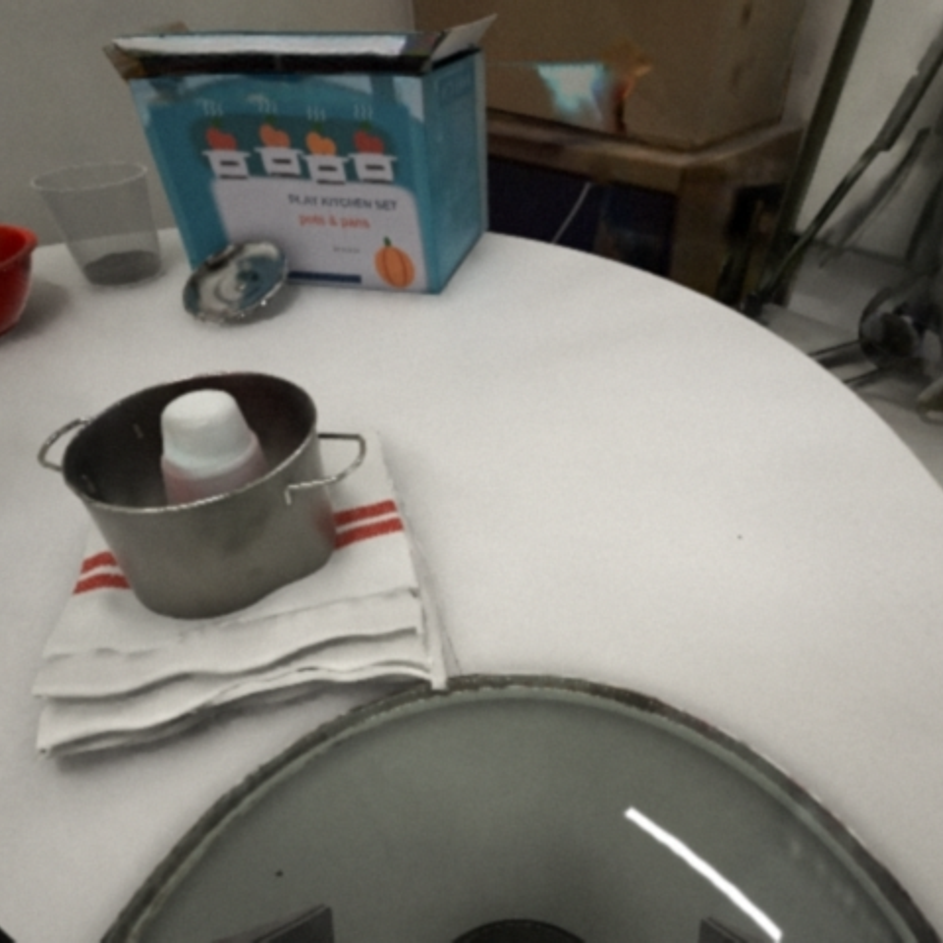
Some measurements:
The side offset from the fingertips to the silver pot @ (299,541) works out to 4 inches to the left.
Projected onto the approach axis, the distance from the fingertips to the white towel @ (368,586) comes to 6 inches.
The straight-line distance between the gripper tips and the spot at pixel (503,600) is 7 inches.
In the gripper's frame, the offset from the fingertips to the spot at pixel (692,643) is 3 inches to the right, 1 inch down and 6 inches forward.
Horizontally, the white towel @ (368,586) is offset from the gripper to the left.
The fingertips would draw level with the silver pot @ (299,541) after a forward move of 6 inches.
